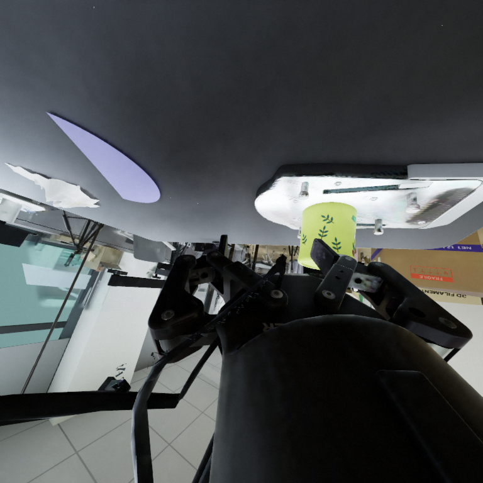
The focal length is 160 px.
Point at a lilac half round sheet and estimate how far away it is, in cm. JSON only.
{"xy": [132, 184], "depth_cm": 36.5}
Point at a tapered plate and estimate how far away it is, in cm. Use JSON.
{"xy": [399, 192], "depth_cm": 20.1}
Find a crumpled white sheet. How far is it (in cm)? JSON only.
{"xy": [61, 192], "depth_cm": 43.7}
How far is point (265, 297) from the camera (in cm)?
7.7
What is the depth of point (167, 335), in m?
0.068
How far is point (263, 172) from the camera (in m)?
0.246
